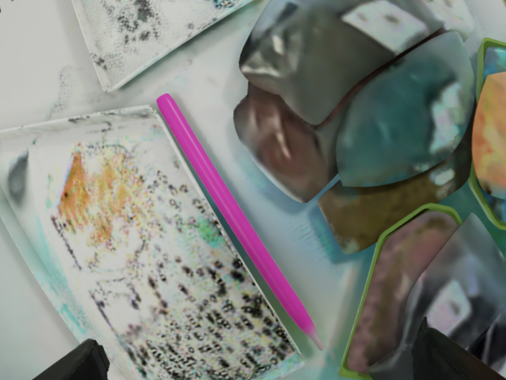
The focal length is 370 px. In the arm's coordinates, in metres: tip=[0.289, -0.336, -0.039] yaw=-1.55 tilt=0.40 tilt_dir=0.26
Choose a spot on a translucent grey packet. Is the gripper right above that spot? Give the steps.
Translucent grey packet: at (451, 298)
Where the gripper would land: (274, 290)
Gap right in the image ≈ 0.070 m
Gap up in the image ≈ -0.001 m
Image right, in the arm's axes = (cos(yaw), sin(yaw)) = (cos(-1.55), sin(-1.55)) = (0.021, -1.000)
Image up, in the arm's axes = (-sin(yaw), cos(yaw)) = (1.000, 0.021)
Move = gap right × image right + gap up × image up = 0.070 × (0.021, -1.000) + (-0.001) × (1.000, 0.021) = (0.000, -0.070) m
Goal = tip + move = (0.289, -0.336) + (0.000, -0.070) = (0.289, -0.406) m
Distance to move = √(0.000² + (-0.070)²) = 0.070 m
Lined up (within 0.02 m)? 0.070 ≥ 0.02, so no
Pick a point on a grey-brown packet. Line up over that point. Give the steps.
Grey-brown packet: at (332, 26)
Where the gripper would land: (274, 290)
Gap right in the image ≈ 0.024 m
Gap up in the image ≈ 0.104 m
Image right, in the arm's axes = (cos(yaw), sin(yaw)) = (cos(-1.55), sin(-1.55)) = (0.021, -1.000)
Image up, in the arm's axes = (-sin(yaw), cos(yaw)) = (1.000, 0.021)
Move = gap right × image right + gap up × image up = 0.024 × (0.021, -1.000) + 0.104 × (1.000, 0.021) = (0.105, -0.022) m
Goal = tip + move = (0.289, -0.336) + (0.105, -0.022) = (0.394, -0.358) m
Distance to move = √(0.105² + (-0.022)²) = 0.107 m
Lined up before the move (within 0.02 m)? 0.107 ≥ 0.02, so no
